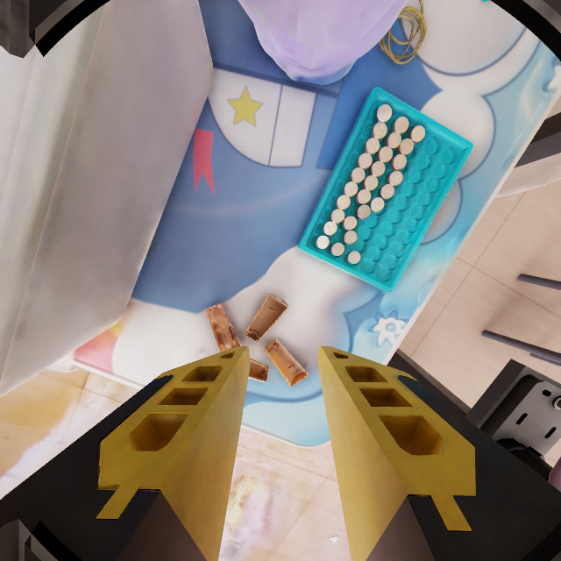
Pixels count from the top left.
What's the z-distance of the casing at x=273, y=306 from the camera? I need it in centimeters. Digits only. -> 17.3
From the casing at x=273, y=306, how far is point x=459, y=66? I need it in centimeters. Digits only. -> 24.4
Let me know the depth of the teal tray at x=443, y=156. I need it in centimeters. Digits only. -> 14.9
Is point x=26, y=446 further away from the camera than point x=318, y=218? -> Yes.
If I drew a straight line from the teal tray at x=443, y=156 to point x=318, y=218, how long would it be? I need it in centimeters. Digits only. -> 11.4
